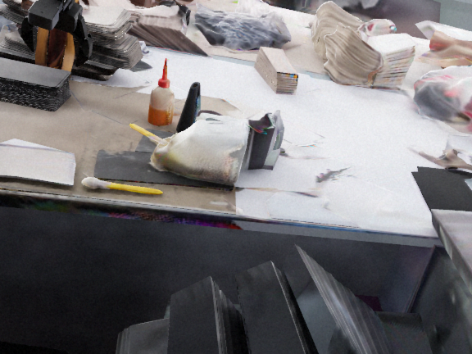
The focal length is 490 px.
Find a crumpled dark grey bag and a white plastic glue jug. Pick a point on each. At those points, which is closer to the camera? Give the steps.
Crumpled dark grey bag: pixel (263, 32), depth ~ 195.0 cm
White plastic glue jug: pixel (226, 140), depth ~ 102.2 cm
Depths: 102.2 < 195.0
Closer to the camera: white plastic glue jug
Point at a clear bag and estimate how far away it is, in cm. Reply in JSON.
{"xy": [438, 89], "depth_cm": 171.5}
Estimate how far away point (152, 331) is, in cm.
81.5
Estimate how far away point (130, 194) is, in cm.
98.7
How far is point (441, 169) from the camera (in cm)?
142.8
